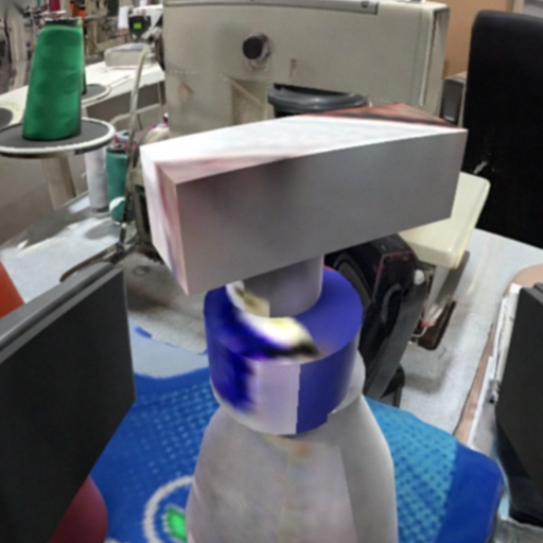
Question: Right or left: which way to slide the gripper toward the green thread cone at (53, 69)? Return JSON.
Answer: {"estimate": "left"}

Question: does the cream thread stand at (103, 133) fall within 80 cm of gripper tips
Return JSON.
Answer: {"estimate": true}

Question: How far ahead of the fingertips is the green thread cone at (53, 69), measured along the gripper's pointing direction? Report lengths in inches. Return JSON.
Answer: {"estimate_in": 11.1}

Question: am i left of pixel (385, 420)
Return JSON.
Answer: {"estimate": true}

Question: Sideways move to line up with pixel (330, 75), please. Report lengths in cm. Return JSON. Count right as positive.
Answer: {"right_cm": 1.3}

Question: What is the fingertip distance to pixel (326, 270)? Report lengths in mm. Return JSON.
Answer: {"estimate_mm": 15}

